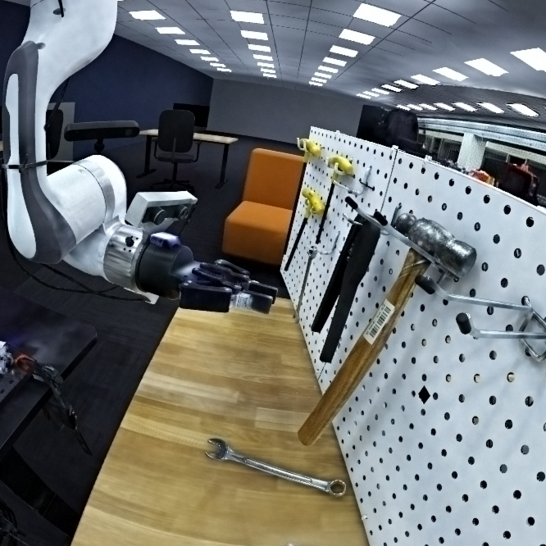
Operator: Please verify whether the lens is less than 18 centimeters from the hammer at x=379, y=325.
Robot: No.
Operator: Depth to the silver wrench at x=322, y=485, please. I need it in centimeters.
Robot: Somewhere near 34.9 centimeters.
Operator: How far does the point at x=275, y=227 lie from the point of view of this shot? I need it in centimeters.
Robot: Approximately 218.5 centimeters.
